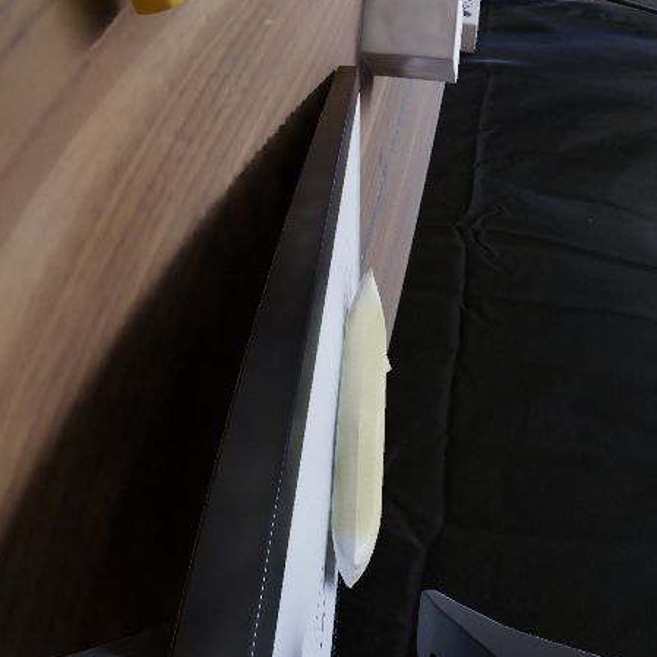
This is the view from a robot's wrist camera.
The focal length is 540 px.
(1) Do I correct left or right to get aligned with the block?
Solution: right
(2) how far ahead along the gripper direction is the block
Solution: 0.20 meters
